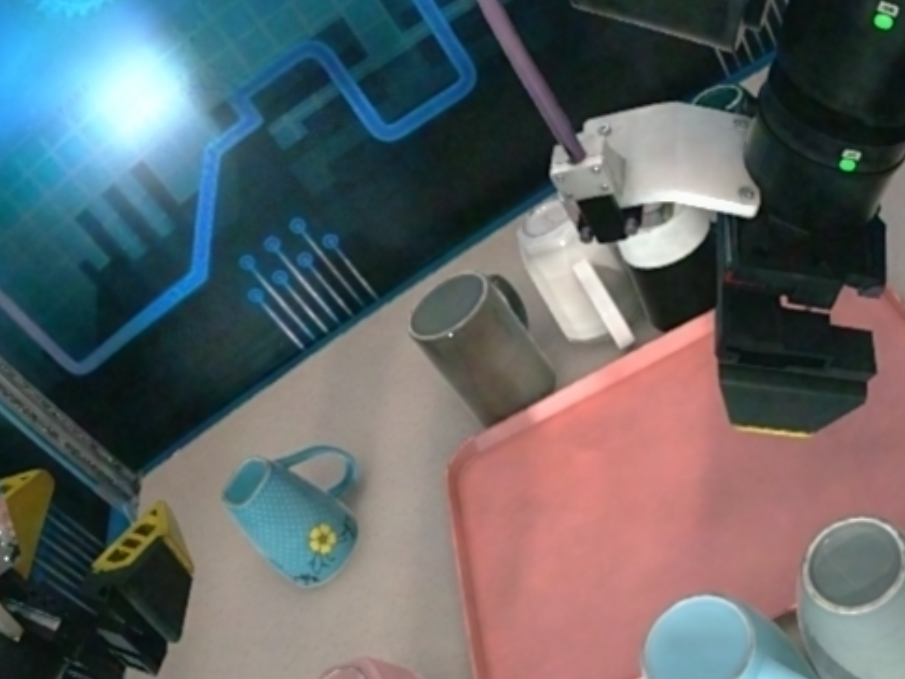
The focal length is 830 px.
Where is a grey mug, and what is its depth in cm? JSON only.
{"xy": [846, 579], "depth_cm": 36.5}
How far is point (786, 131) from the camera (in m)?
0.268
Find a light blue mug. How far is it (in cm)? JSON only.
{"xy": [717, 668], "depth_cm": 36.2}
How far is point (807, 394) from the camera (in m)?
0.305
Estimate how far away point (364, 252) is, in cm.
93.2
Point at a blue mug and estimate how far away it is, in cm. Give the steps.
Location: (320, 521)
Edges: (257, 455), (352, 550)
Span in the image = √((352 − 257)² + (550 − 455)²) = 134 px
Real span ≈ 11.3 cm
Distance = focal length × real span / span in the image = 830 × 11.3 / 134 = 70.0 cm
